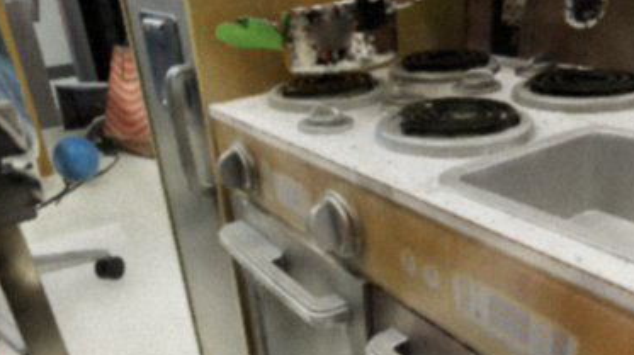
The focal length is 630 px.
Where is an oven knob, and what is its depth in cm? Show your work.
Position in the image: (322, 225)
Endpoints: (328, 197), (328, 251)
Apparent span = 251 - 197 = 54 px
Physical span: about 4.4 cm
Distance from the camera = focal length * physical span / apparent span = 630 * 4.4 / 54 = 51.3 cm
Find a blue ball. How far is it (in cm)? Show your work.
Position in the image: (84, 162)
Endpoints: (76, 136), (76, 181)
Apparent span = 181 - 136 = 45 px
Physical span: about 15.7 cm
Distance from the camera = focal length * physical span / apparent span = 630 * 15.7 / 45 = 219.8 cm
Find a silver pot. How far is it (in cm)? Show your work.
Position in the image: (345, 46)
Endpoints: (340, 2), (351, 69)
Apparent span = sqrt((351 - 340)^2 + (69 - 2)^2) = 68 px
Physical span: about 6.2 cm
Distance from the camera = focal length * physical span / apparent span = 630 * 6.2 / 68 = 57.4 cm
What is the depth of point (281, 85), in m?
0.720
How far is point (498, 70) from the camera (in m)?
0.744
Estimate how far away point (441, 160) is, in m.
0.485
